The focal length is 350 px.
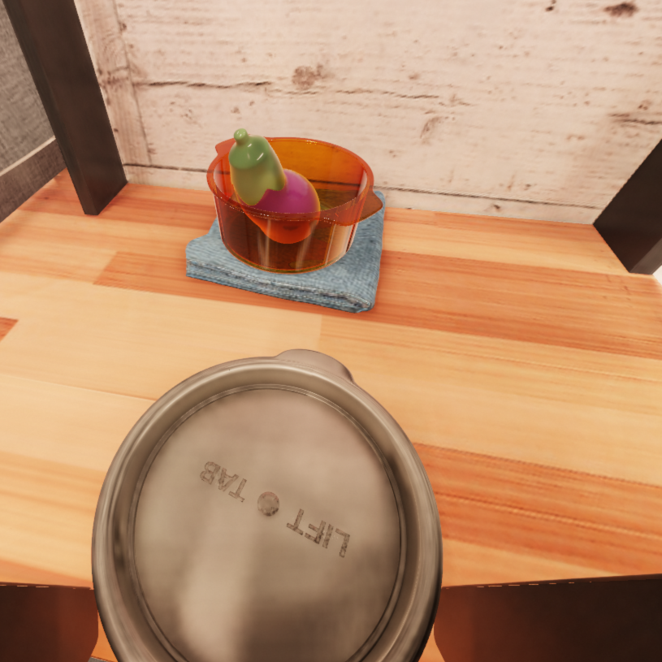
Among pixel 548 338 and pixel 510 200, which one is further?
pixel 510 200

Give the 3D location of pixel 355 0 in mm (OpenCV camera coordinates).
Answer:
(7, -159, 166)

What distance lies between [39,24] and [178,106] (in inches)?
2.92

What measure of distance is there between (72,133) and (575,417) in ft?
0.93

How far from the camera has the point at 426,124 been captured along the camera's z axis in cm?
21.2

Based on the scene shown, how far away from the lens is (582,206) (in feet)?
0.84

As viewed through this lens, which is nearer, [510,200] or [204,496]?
[204,496]

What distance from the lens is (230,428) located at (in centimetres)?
8.1

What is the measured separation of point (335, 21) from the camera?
17.2cm

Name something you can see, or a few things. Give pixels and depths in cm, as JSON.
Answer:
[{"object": "purple toy eggplant", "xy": [282, 192], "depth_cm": 15.3}, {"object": "blue cloth", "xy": [344, 282], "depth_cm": 18.1}]

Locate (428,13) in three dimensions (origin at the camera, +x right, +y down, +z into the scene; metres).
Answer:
(0.041, -0.152, 0.173)

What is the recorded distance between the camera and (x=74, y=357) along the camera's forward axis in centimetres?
13.8

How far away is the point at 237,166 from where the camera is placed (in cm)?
13.3

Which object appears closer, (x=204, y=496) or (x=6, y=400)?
(x=204, y=496)

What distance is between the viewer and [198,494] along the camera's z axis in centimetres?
7.1

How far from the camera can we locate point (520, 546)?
5.12 inches

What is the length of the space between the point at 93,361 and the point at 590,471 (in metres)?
0.20

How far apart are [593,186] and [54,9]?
31.6 centimetres
